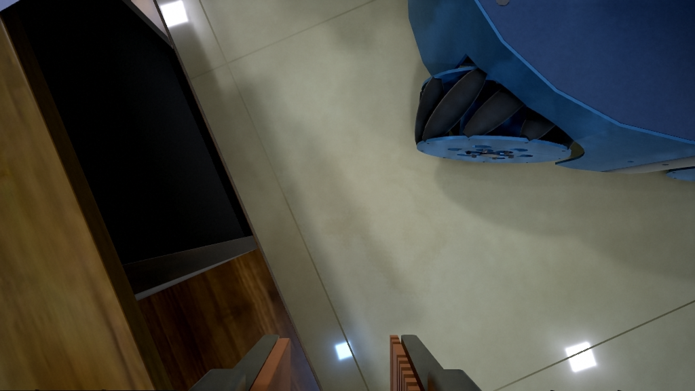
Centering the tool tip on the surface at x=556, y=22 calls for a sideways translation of 0.19 m right.
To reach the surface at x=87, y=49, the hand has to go left.
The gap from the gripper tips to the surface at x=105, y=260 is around 0.16 m.
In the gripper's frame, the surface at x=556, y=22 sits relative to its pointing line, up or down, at 0.21 m up.
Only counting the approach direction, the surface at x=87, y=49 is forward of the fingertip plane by 0.21 m.
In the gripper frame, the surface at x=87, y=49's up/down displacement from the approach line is 0.16 m up.
